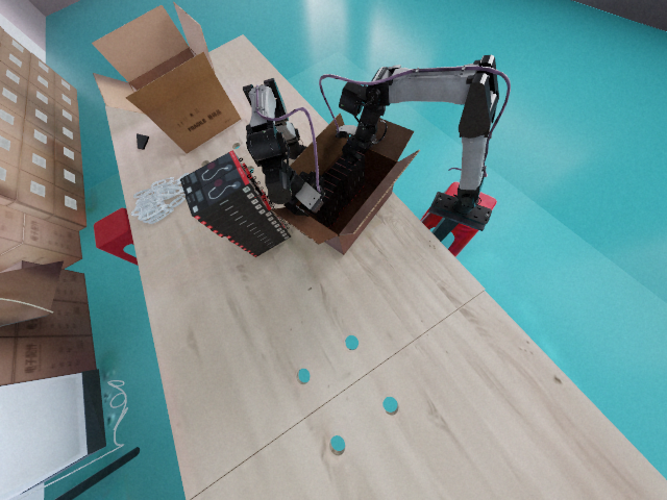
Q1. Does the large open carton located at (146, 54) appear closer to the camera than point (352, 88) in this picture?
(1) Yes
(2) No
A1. (2) No

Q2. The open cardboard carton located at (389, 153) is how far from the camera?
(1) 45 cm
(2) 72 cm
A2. (2) 72 cm

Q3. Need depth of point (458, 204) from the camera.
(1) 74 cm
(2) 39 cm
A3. (1) 74 cm

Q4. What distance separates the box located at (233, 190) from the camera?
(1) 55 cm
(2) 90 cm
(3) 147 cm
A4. (1) 55 cm

